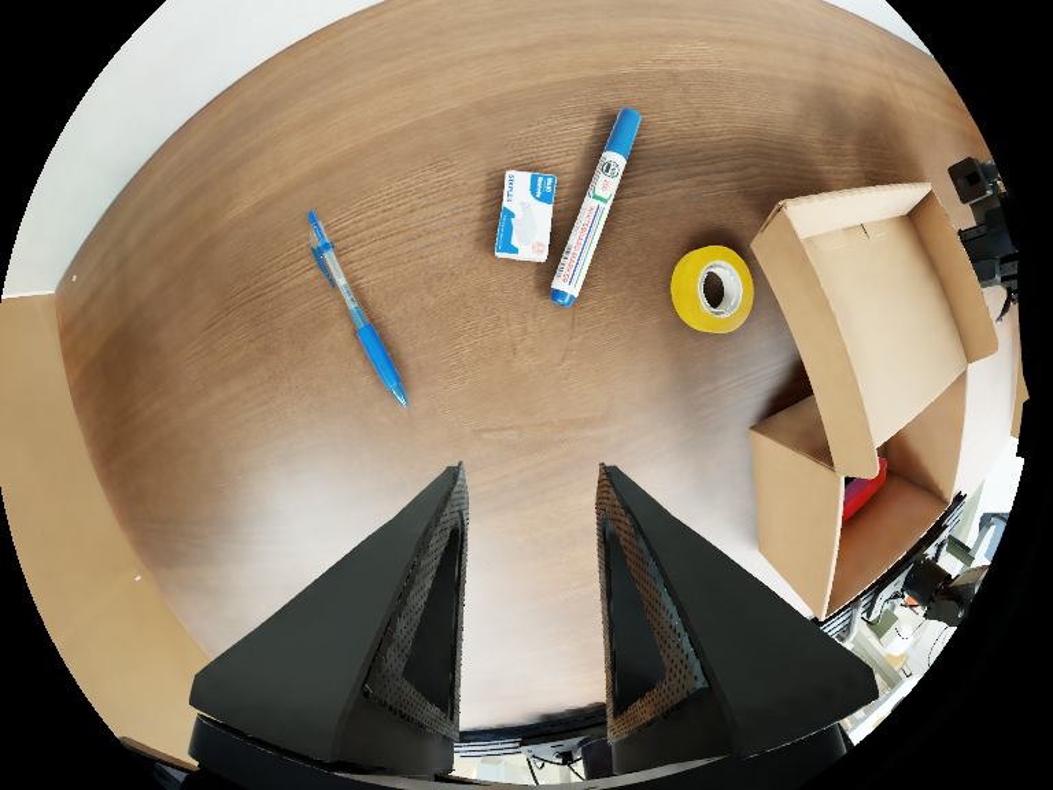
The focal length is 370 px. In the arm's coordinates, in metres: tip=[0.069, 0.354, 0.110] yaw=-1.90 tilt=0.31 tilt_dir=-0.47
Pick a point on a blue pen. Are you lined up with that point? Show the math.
Blue pen: at (370, 339)
Going straight down, the gripper lands at: (522, 384)
Gap right in the picture ≈ -0.093 m
Gap up in the picture ≈ 0.032 m
Picture right, in the arm's axes = (cos(yaw), sin(yaw)) = (cos(-1.90), sin(-1.90)) = (-0.323, -0.946)
Picture up, in the arm's axes = (-sin(yaw), cos(yaw)) = (0.946, -0.323)
Move = gap right * picture right + gap up * picture up = -0.093 * (-0.323, -0.946) + 0.032 * (0.946, -0.323) = (0.060, 0.078) m
New position = tip + move = (0.069, 0.354) + (0.060, 0.078) = (0.129, 0.432) m
Length of the move = sqrt(0.060^2 + 0.078^2) = 0.098 m
Lined up (within 0.02 m)? 0.098 >= 0.02, so no
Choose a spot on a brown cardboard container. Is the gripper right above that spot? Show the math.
Brown cardboard container: at (838, 261)
Going straight down, the gripper lands at: (522, 384)
Gap right in the picture ≈ 0.189 m
Gap up in the picture ≈ 0.089 m
Picture right, in the arm's axes = (cos(yaw), sin(yaw)) = (cos(-1.90), sin(-1.90)) = (-0.323, -0.946)
Picture up, in the arm's axes = (-sin(yaw), cos(yaw)) = (0.946, -0.323)
Move = gap right * picture right + gap up * picture up = 0.189 * (-0.323, -0.946) + 0.089 * (0.946, -0.323) = (0.023, -0.208) m
New position = tip + move = (0.069, 0.354) + (0.023, -0.208) = (0.092, 0.146) m
Length of the move = sqrt(0.023^2 + (-0.208)^2) = 0.209 m
Lined up (within 0.02 m)? 0.209 >= 0.02, so no
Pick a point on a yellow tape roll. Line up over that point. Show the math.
Yellow tape roll: at (734, 279)
Going straight down, the gripper lands at: (522, 384)
Gap right in the picture ≈ 0.136 m
Gap up in the picture ≈ 0.072 m
Picture right, in the arm's axes = (cos(yaw), sin(yaw)) = (cos(-1.90), sin(-1.90)) = (-0.323, -0.946)
Picture up, in the arm's axes = (-sin(yaw), cos(yaw)) = (0.946, -0.323)
Move = gap right * picture right + gap up * picture up = 0.136 * (-0.323, -0.946) + 0.072 * (0.946, -0.323) = (0.024, -0.152) m
New position = tip + move = (0.069, 0.354) + (0.024, -0.152) = (0.093, 0.202) m
Length of the move = sqrt(0.024^2 + (-0.152)^2) = 0.154 m
Lined up already (within 0.02 m)? 0.154 >= 0.02, so no
